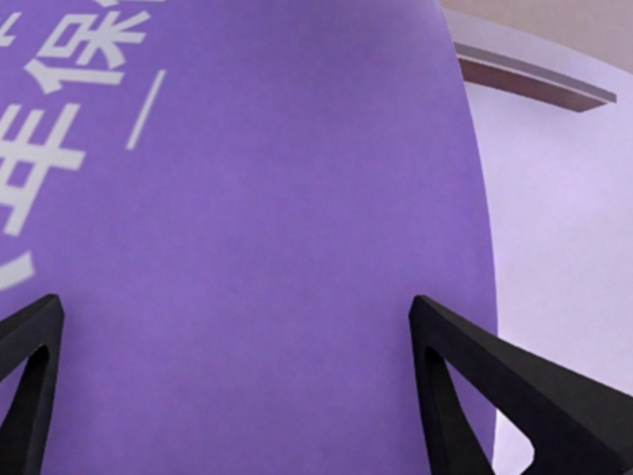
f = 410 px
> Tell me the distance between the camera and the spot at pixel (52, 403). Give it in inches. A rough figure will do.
4
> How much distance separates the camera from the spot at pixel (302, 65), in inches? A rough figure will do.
6
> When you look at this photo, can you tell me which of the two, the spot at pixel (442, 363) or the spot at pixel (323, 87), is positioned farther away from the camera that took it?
spot at pixel (323, 87)
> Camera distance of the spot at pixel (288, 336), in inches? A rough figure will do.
4
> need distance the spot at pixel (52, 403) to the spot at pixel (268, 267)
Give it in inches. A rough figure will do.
3
